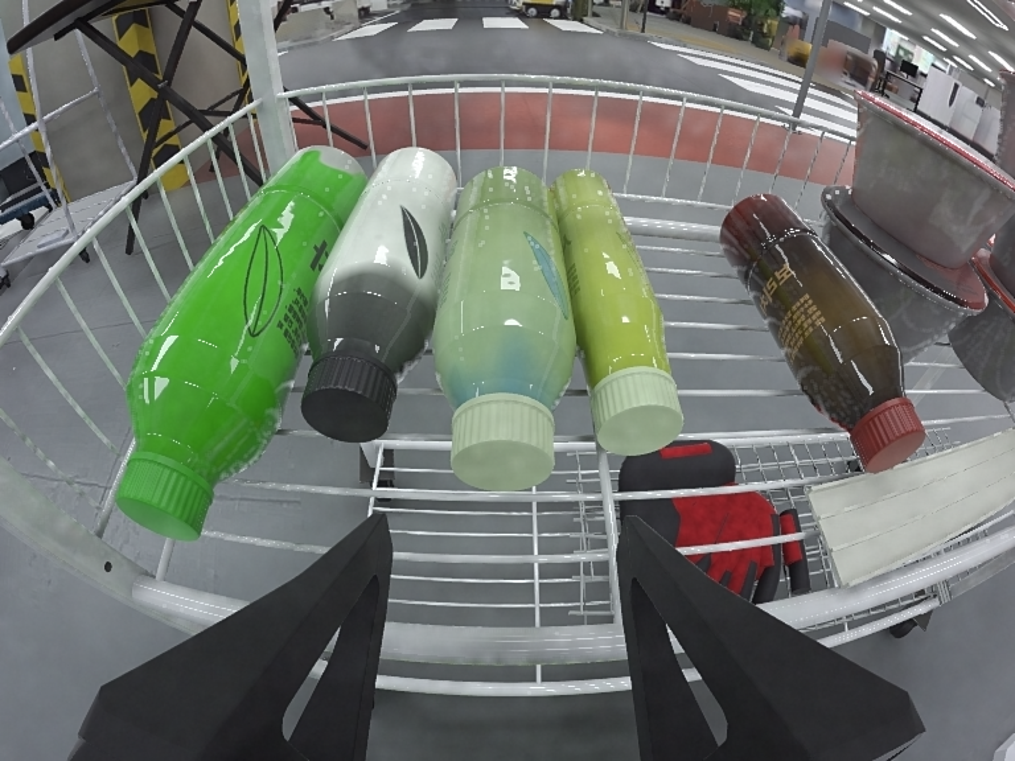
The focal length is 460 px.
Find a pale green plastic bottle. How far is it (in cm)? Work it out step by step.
Location: (517, 230)
Edges: (440, 289), (569, 291)
Apparent span = √((569 − 440)² + (291 − 289)²) = 129 px
True span ≈ 4.8 cm
Distance from the camera = focal length × true span / apparent span = 460 × 4.8 / 129 = 17.1 cm
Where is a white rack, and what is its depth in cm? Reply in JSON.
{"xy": [183, 612], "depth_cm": 11.7}
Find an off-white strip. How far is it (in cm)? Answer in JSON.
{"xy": [854, 510], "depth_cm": 14.2}
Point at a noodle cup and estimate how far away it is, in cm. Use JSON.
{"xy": [936, 217], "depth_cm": 14.7}
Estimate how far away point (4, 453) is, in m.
0.524
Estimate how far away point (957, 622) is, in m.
0.380
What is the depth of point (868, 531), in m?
0.135
